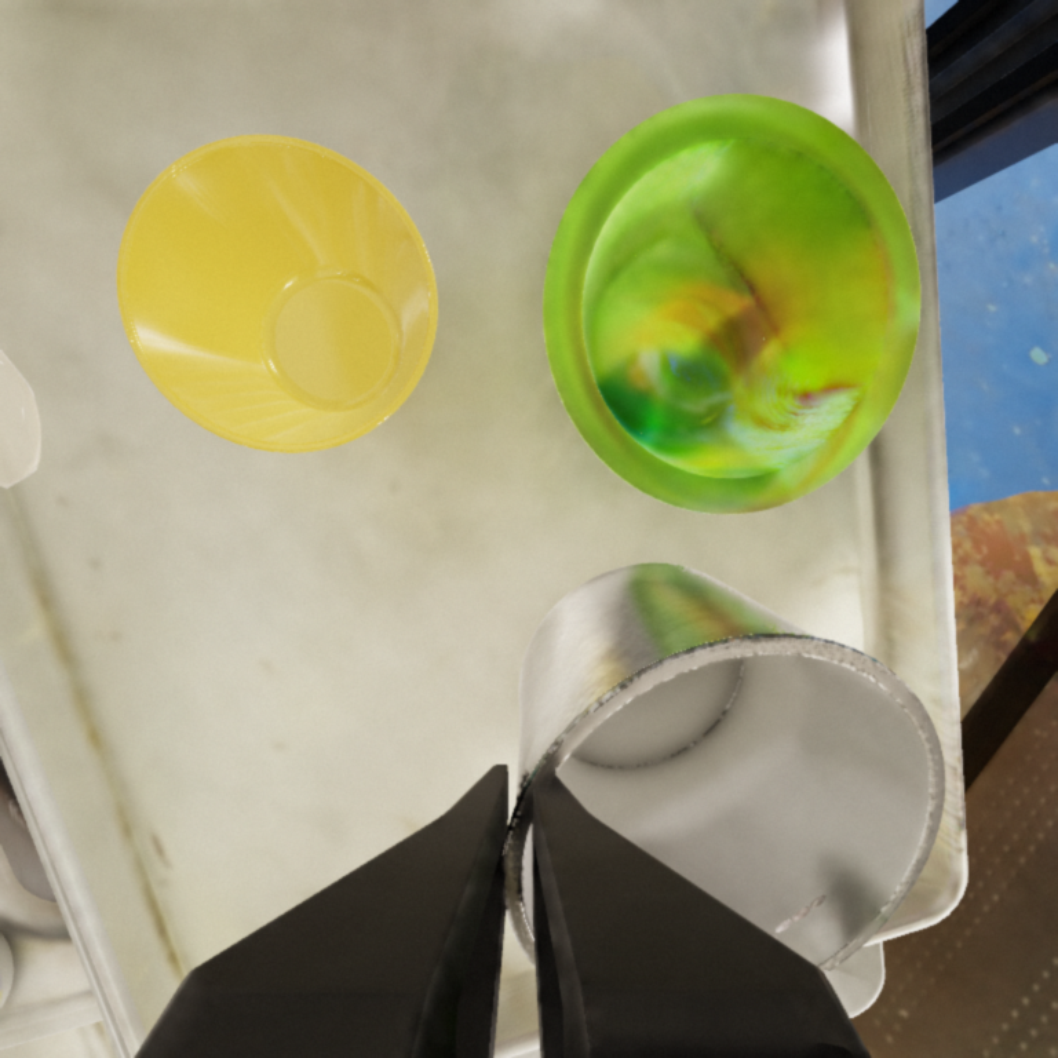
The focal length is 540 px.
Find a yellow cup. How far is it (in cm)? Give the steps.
Location: (201, 236)
Edge pixels: (169, 400), (384, 186)
Size in pixels = √((384 - 169)² + (400 - 186)²) = 303 px
True size ≈ 8.9 cm
Distance = focal length × true size / size in pixels = 540 × 8.9 / 303 = 15.9 cm
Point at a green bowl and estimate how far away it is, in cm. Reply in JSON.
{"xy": [825, 211], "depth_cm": 20.0}
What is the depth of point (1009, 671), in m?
1.246
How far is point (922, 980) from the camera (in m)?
1.052
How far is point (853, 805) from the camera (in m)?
0.124
